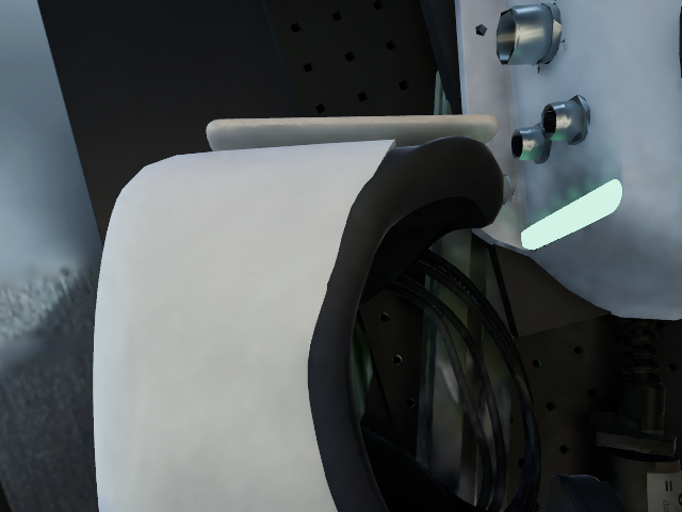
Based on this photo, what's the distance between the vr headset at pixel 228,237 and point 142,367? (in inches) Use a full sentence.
The direct distance between the vr headset at pixel 228,237 and point 142,367 works out to 1.7 inches.
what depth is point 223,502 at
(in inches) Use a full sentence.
The range from the camera to point 223,502 is 5.2 inches.
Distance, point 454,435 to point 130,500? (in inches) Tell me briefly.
Straight-line distance, point 454,435 to point 130,500: 6.3 inches.
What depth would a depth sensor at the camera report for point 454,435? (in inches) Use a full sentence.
Measured from the camera, point 454,435 is 9.6 inches away.
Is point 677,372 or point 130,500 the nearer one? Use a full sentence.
Between point 677,372 and point 130,500, the one more in the foreground is point 130,500.
